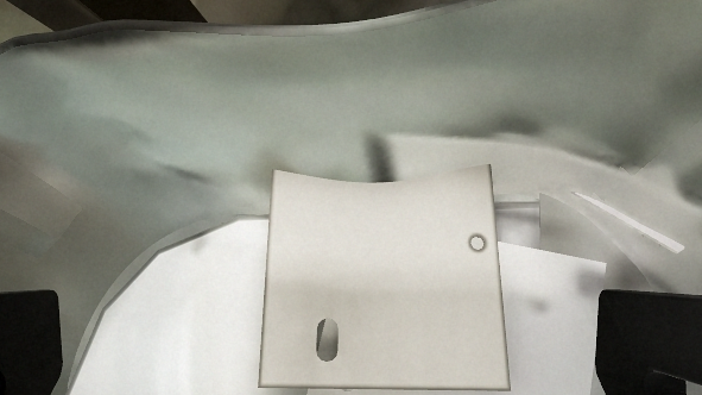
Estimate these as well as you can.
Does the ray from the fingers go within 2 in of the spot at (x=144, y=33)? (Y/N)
N
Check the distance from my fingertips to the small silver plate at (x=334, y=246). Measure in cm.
approx. 8.3 cm
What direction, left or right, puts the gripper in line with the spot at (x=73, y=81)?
left
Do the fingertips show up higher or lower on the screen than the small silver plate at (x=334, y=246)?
lower
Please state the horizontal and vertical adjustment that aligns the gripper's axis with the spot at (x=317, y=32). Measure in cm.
left: 0.3 cm; up: 4.9 cm
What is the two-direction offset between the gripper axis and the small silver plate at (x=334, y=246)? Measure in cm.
left: 0.1 cm; down: 1.5 cm
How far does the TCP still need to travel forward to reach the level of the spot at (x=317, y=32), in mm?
approx. 33 mm
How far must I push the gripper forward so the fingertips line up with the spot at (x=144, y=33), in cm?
approx. 4.1 cm
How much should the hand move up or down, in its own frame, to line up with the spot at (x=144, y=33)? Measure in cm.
up: 4.9 cm
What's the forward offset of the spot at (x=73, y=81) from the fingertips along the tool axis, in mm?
approx. 57 mm
